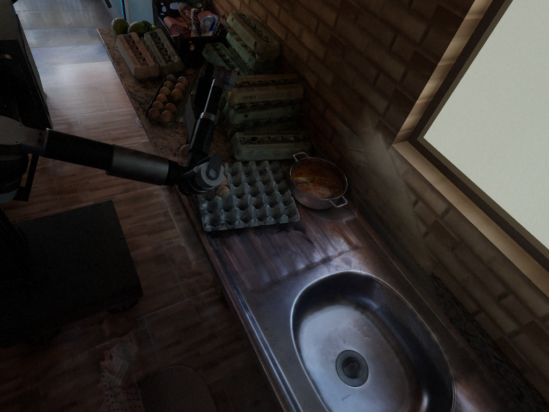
Input: How far back from the lens is the green egg carton at (171,69)? Answer in a sentence.
Output: I'd estimate 4.7 ft.
Input: camera to the blue flip flop at (212,19) distance pls
Tell me briefly.
Output: Somewhere near 5.3 ft.
Input: What's the depth of the beige egg carton at (280,92) in this frame? Tell me briefly.
Output: Maybe 4.0 ft.
Input: Tell me how far into the scene the gray egg tray at (271,198) sits, measured from the camera. Answer in a sentence.
Output: The gray egg tray at (271,198) sits about 3.6 ft away.
Input: Give me the direct distance from the spot at pixel (349,292) to the gray egg tray at (271,198). Tell me briefly.
Output: Looks like 1.3 ft.
Input: Between the spot at pixel (447,182) and the spot at pixel (125,211), which is at greater depth? Answer in a sentence.
Output: The spot at pixel (125,211) lies farther out.
Input: Depth estimate for the spot at pixel (262,232), please. Tell me briefly.
Output: Roughly 3.5 ft from the viewpoint.
